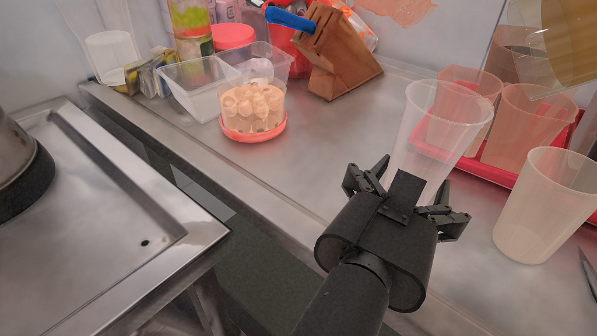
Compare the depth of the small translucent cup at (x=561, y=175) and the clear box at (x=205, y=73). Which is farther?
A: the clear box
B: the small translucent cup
A
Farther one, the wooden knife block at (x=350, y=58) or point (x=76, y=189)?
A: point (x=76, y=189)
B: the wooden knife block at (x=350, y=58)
B
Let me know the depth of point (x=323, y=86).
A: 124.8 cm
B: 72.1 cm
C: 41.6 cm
B
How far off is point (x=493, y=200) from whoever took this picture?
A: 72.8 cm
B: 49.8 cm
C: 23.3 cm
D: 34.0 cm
B
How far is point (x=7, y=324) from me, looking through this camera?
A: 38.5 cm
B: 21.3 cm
A
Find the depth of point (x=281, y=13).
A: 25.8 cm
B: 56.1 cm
B
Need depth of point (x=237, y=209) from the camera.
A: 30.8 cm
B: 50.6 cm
B
